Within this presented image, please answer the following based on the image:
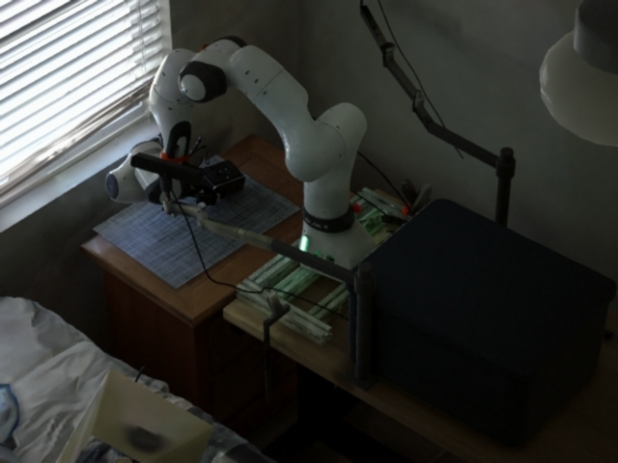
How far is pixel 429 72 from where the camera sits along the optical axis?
4.995 metres

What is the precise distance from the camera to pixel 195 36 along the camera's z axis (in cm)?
496.6

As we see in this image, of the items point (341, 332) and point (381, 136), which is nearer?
point (341, 332)

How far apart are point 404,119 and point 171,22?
0.732 m

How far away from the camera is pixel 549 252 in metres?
4.285

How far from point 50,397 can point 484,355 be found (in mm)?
1068

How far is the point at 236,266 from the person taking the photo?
189.17 inches

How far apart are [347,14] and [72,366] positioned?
4.276ft

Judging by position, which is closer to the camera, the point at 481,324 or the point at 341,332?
the point at 481,324

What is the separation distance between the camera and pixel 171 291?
15.530 ft

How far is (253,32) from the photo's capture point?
5.149 metres

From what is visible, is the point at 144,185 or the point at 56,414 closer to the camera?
the point at 56,414

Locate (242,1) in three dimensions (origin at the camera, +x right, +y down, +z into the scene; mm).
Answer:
(-179, -624, 5049)

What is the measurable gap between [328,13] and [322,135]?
90.1cm

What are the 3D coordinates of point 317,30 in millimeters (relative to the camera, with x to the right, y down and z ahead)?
(23, -567, 5246)

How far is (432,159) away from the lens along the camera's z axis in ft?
16.960

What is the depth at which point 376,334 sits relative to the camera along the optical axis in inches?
167.31
